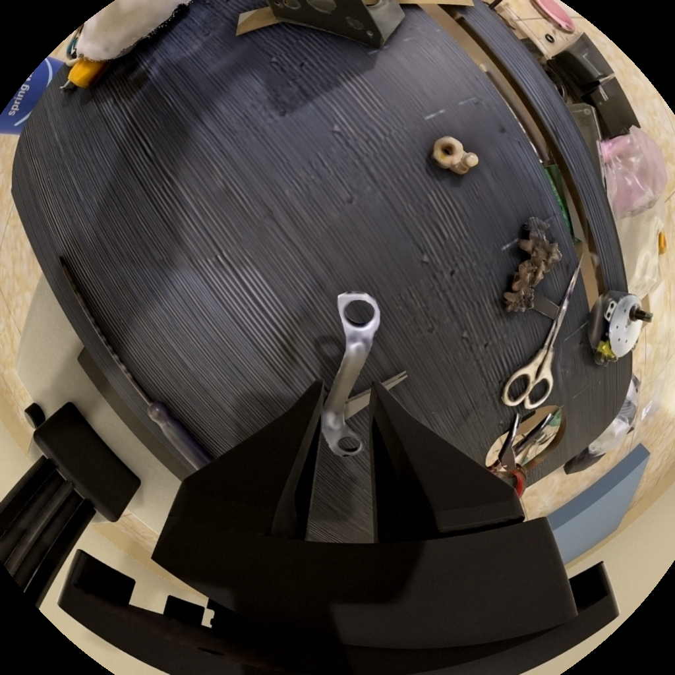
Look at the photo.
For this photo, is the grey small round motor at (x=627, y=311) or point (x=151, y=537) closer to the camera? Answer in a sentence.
Between the grey small round motor at (x=627, y=311) and point (x=151, y=537), the one that comes first in depth is the grey small round motor at (x=627, y=311).

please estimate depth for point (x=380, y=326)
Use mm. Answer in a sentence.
The range from the camera to point (x=380, y=326) is 147 millimetres.

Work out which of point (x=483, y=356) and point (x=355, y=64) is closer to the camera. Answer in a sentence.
Measured from the camera, the closer of point (x=483, y=356) and point (x=355, y=64) is point (x=355, y=64).

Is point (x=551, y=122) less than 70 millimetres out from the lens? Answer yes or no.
no

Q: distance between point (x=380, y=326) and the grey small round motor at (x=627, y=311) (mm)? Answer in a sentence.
The segment joining point (x=380, y=326) and the grey small round motor at (x=627, y=311) has a length of 175 millimetres.

